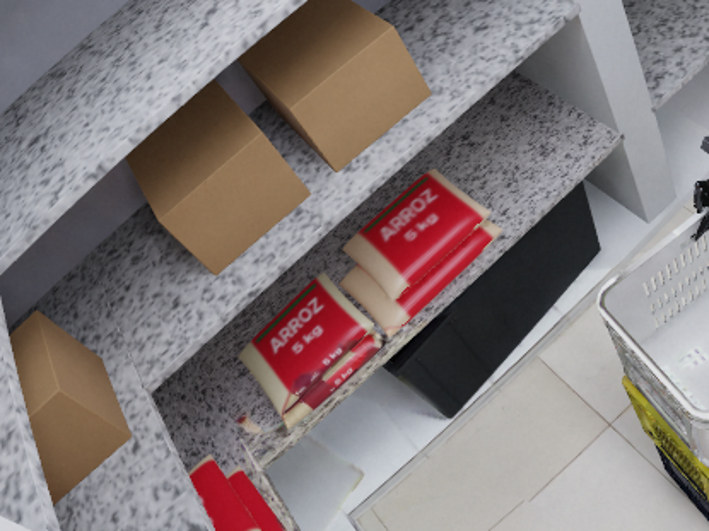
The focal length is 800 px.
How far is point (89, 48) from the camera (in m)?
1.86
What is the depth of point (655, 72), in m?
2.48
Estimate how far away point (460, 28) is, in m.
2.15
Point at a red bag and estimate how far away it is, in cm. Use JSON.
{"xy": [311, 400], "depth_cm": 217.7}
